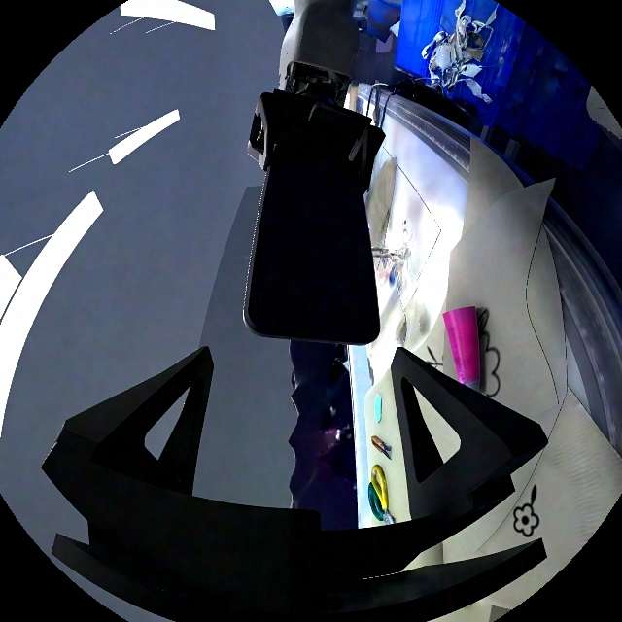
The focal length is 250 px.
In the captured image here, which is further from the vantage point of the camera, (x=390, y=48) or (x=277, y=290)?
(x=390, y=48)

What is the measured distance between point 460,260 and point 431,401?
0.23 meters

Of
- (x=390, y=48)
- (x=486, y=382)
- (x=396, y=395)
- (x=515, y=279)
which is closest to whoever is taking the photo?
(x=396, y=395)

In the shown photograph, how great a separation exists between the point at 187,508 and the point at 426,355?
1.180 feet

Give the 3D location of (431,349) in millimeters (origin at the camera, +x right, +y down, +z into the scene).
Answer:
(170, 54, 317)

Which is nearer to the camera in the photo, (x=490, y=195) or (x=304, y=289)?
(x=304, y=289)

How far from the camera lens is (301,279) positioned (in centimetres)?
12.9

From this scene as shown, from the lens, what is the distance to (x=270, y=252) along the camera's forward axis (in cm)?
12.9

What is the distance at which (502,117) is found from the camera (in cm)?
33.2

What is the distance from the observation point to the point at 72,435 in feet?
0.12

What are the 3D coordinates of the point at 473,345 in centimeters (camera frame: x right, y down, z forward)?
(15.5, 3.3, 20.0)

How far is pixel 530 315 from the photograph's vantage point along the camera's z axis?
0.467ft

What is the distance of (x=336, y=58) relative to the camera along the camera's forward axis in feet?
0.68

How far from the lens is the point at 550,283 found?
0.12 metres

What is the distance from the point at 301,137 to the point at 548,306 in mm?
272

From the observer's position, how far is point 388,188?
0.46 m

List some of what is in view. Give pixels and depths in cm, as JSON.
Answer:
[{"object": "pink cone", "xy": [461, 334], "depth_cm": 20.5}, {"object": "beige fabric", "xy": [546, 273], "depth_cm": 12.3}, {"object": "black phone", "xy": [290, 262], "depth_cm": 13.0}]

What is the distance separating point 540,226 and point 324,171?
0.17 metres
